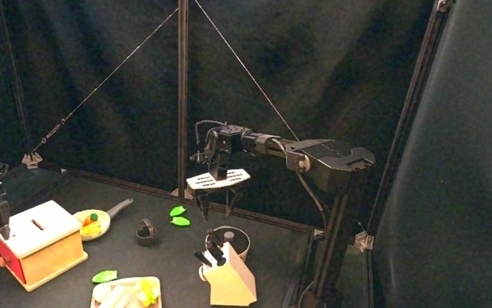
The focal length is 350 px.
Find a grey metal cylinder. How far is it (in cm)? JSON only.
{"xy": [150, 241], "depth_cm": 97.0}
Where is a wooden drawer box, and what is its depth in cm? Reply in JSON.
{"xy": [40, 232], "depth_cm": 82.8}
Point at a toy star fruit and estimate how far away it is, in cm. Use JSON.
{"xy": [148, 291], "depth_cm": 78.4}
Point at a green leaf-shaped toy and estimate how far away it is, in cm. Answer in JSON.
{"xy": [108, 276], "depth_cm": 86.7}
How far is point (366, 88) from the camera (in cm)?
88.2
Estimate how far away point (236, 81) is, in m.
0.968
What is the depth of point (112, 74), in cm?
106.5
